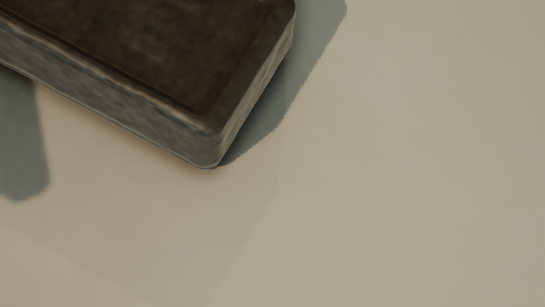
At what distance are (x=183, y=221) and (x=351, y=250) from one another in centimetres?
4.8

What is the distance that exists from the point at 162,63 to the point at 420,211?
0.085 metres

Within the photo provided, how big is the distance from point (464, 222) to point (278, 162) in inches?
2.19

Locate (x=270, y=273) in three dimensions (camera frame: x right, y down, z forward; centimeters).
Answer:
(-0.1, 3.4, 59.8)

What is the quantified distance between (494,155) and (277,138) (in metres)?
0.063

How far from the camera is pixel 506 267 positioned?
0.603 meters

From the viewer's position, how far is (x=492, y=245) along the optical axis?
0.605m

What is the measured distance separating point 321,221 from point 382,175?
2.3 cm

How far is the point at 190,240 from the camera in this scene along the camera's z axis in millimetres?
601

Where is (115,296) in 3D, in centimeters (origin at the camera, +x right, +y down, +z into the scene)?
(-4.4, 3.9, 59.4)

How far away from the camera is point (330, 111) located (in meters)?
0.618

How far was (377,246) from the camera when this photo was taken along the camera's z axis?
60.3cm

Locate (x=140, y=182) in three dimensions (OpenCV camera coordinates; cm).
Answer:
(-3.7, 0.8, 60.7)

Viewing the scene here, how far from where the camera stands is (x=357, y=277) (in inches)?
23.59

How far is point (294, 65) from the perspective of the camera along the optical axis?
62.3cm

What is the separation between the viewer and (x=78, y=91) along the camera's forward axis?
60.0 cm

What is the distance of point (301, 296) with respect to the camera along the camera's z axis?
23.48 inches

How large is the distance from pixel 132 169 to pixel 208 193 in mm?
23
